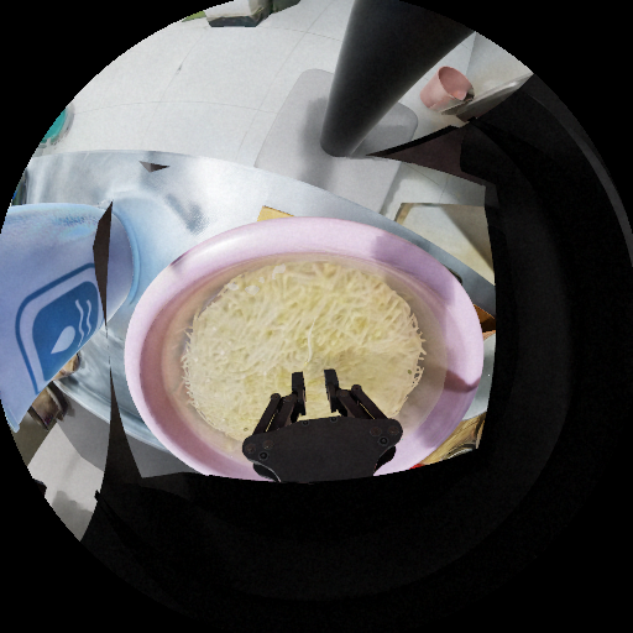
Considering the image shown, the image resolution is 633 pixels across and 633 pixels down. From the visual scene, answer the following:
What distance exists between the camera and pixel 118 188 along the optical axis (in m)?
0.18

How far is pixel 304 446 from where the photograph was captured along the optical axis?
0.11 metres

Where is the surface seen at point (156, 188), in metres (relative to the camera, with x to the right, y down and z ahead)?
(-0.198, -0.158, 0.197)

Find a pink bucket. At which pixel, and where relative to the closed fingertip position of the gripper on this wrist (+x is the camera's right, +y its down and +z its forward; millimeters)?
(440, 100), offset (575, -1041, 400)

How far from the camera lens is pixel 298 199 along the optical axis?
0.726ft

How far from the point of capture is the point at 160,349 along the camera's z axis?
0.16 meters

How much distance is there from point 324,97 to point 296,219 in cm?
82.0

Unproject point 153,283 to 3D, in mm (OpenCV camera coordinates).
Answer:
(-101, -20, 113)

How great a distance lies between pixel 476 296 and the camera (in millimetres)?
281

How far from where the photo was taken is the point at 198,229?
0.23 meters

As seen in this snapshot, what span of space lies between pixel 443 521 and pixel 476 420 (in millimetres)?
538

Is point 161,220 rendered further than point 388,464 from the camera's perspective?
No

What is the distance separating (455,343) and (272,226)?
0.17 m

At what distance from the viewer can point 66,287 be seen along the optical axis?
109 mm

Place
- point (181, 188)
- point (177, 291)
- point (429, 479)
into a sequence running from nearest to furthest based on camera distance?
point (429, 479), point (177, 291), point (181, 188)

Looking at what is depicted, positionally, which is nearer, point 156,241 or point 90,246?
point 90,246

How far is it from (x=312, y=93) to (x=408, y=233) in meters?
0.73

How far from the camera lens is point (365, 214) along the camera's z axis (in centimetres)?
23.1
